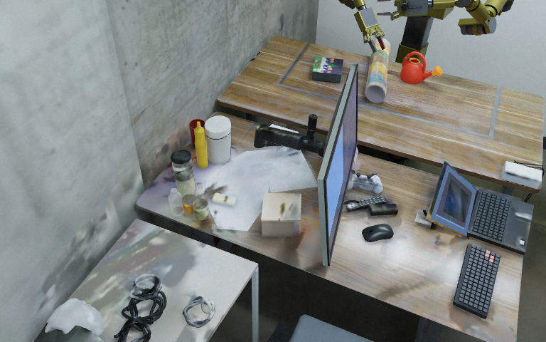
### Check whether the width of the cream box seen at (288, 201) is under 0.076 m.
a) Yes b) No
b

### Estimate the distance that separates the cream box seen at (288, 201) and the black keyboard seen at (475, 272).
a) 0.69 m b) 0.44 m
a

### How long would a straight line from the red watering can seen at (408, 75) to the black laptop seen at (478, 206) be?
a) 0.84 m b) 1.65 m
a

